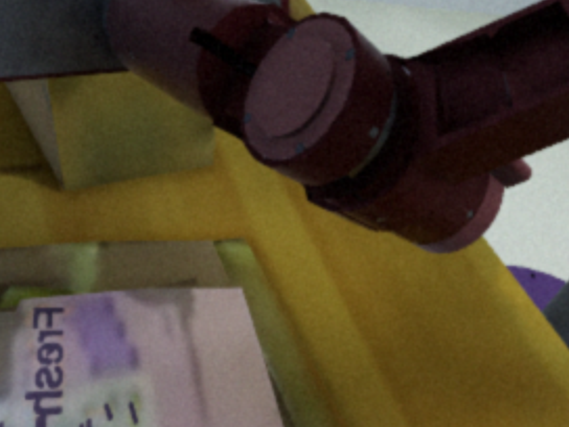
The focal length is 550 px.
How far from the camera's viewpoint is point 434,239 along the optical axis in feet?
0.720

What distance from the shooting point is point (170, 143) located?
533mm

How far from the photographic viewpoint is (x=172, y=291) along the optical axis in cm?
34.2

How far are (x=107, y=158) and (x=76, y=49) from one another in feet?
0.787

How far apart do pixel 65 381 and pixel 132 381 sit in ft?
0.099

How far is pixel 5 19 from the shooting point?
26.3cm

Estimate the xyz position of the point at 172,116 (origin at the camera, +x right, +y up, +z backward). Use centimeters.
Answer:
(-8.8, 7.8, -51.5)

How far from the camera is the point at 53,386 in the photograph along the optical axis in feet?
0.942

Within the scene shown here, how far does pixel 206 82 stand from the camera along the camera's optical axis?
0.201m

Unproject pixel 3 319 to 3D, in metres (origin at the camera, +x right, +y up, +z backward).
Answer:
(-0.140, -0.058, -0.314)

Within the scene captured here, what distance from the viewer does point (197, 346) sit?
316 mm

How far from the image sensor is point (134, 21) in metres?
0.238

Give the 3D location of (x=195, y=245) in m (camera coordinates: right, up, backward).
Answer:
(-0.063, -0.029, -0.445)

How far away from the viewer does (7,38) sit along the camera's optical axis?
0.872 feet
